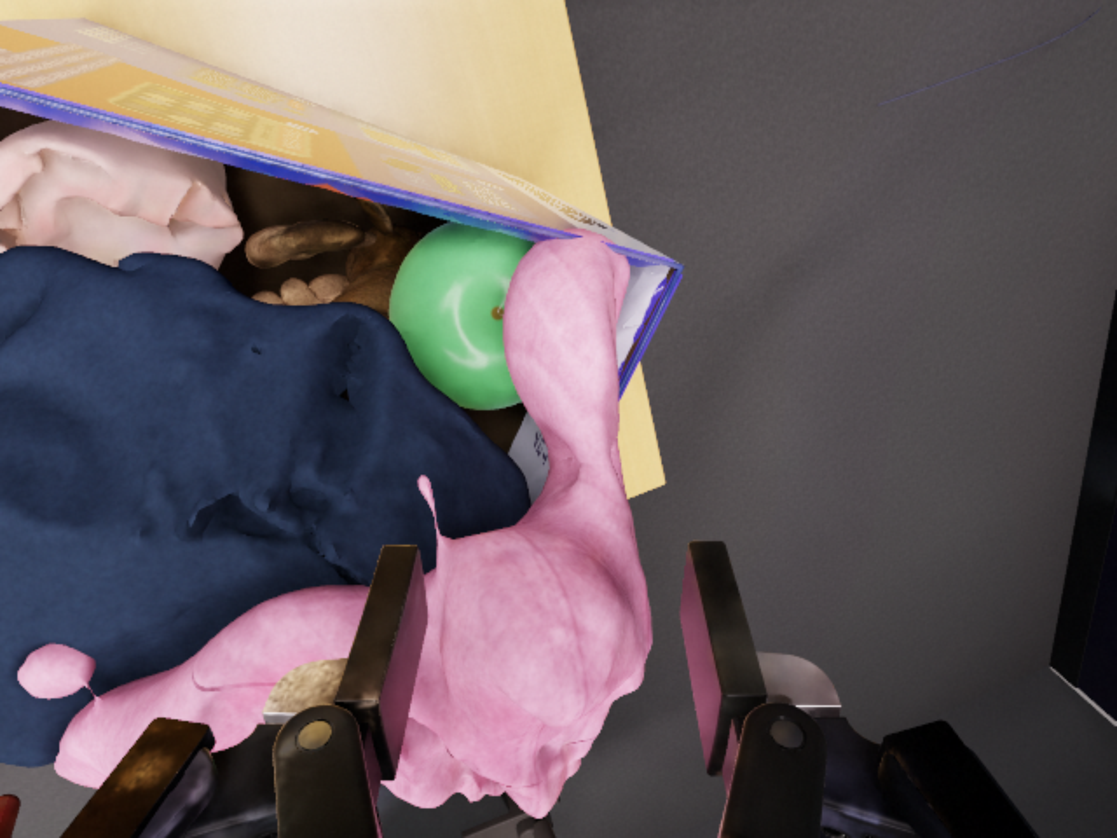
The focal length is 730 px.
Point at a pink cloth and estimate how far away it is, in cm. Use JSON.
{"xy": [548, 604], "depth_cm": 18.6}
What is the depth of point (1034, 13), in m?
1.326
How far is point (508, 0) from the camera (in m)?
0.416
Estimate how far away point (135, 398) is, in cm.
22.5
